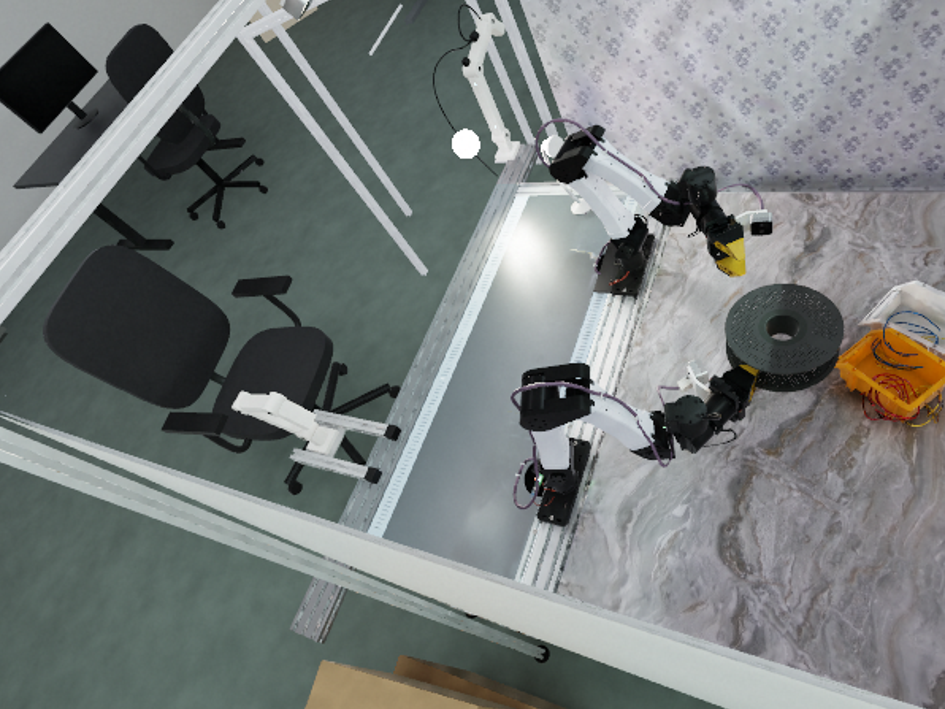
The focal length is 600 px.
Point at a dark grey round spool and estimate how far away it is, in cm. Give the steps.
Pixel: (776, 318)
Edge pixels: (784, 284), (784, 391)
Apparent size = 391 - 284 = 107 px
True size ≈ 20.5 cm
Depth = focal length * true size / apparent size = 600 * 20.5 / 107 = 115.0 cm
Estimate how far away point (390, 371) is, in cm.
279.5
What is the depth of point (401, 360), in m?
2.81
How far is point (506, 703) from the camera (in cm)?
146.1
